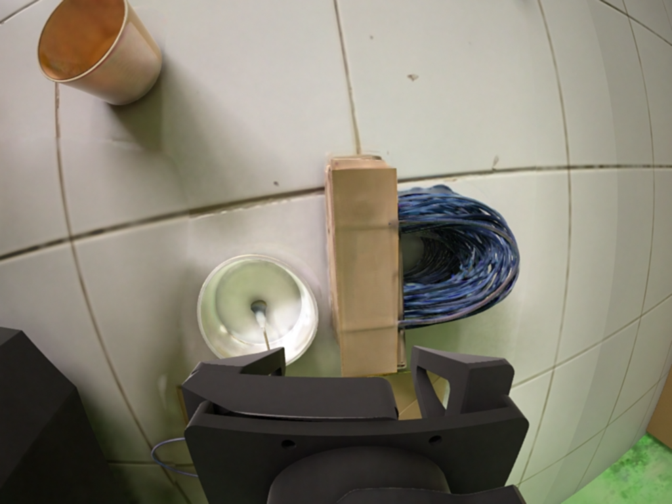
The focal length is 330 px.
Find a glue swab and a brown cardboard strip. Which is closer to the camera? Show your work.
Glue swab: pixel (259, 309), depth ≈ 29.5 cm
Brown cardboard strip: pixel (366, 234), depth ≈ 22.8 cm
Depths: 22.8 < 29.5
Answer: brown cardboard strip
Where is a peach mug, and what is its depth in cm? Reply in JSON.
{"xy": [77, 40], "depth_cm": 17.8}
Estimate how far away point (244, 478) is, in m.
0.080
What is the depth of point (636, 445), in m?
0.655
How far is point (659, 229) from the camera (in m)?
0.435
